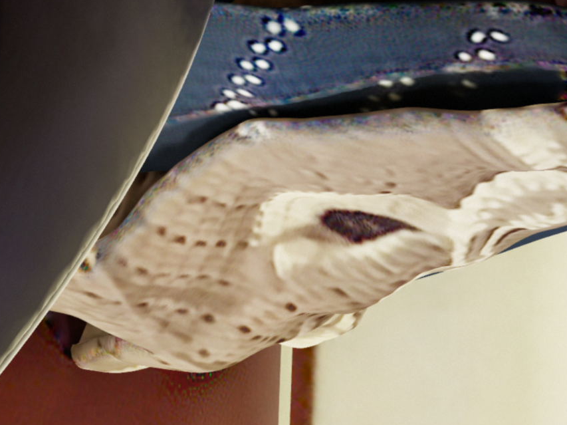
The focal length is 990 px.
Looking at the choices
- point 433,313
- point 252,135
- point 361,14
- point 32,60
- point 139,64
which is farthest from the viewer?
point 433,313

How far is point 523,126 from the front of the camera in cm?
33.8

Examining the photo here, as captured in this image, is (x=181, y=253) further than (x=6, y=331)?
Yes

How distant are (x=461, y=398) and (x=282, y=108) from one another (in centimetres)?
45.4

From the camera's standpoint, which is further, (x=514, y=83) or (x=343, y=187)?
(x=343, y=187)

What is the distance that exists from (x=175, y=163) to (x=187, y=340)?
8.4cm

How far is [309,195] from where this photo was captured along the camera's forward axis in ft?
1.398

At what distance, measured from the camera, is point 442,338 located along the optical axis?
80.0 cm

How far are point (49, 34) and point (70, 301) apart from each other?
1.012 ft

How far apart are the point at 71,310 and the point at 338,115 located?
0.165 m

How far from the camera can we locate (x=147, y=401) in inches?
26.80

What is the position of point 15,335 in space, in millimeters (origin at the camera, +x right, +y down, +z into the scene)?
(-46, 21, 171)

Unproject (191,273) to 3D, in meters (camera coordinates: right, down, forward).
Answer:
(-0.041, 0.027, 0.442)

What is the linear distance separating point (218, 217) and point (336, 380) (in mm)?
442

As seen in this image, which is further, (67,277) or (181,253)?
(181,253)

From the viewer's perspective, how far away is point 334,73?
37.7cm

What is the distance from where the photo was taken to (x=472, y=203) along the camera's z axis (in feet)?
1.310

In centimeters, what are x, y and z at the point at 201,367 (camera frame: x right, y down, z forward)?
(-3.9, 7.4, 47.4)

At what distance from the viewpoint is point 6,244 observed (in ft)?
0.523

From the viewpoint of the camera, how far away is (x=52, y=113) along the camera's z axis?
158mm

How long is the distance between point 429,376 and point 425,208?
1.348ft

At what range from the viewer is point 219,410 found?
0.758 meters

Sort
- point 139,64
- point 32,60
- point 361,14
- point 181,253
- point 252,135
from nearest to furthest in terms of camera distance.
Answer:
point 32,60 → point 139,64 → point 361,14 → point 252,135 → point 181,253
